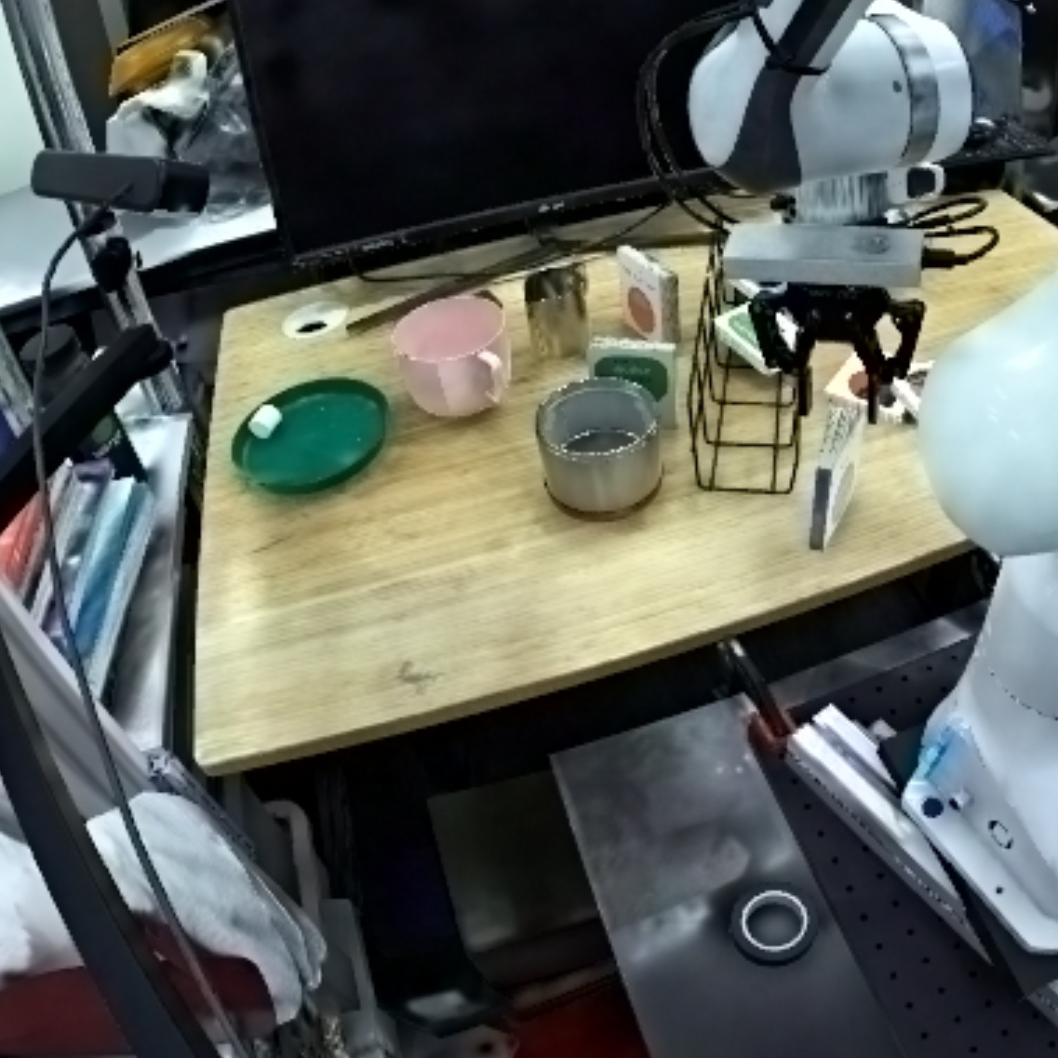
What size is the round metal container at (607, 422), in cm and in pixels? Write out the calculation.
Physical size ≈ 14.2 cm
Edge pixels: (595, 377), (604, 521)
Size in pixels = √((604 - 595)² + (521 - 377)²) = 144 px
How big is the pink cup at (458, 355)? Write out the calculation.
Physical size ≈ 12.1 cm
Edge pixels: (399, 370), (509, 343)
Size in pixels = √((509 - 399)² + (370 - 343)²) = 113 px
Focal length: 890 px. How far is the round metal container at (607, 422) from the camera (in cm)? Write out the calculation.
Depth = focal length · physical size / size in pixels = 890 · 14.2 / 144 = 87.8 cm
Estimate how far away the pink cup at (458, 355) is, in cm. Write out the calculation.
Depth = focal length · physical size / size in pixels = 890 · 12.1 / 113 = 95.3 cm
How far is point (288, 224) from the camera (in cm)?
109.2
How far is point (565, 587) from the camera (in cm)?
76.4
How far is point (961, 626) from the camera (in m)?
0.750
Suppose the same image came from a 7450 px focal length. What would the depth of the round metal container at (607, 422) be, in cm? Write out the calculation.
Depth = focal length · physical size / size in pixels = 7450 · 14.2 / 144 = 734.7 cm
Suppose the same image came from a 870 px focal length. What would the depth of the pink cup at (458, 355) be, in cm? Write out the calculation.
Depth = focal length · physical size / size in pixels = 870 · 12.1 / 113 = 93.2 cm
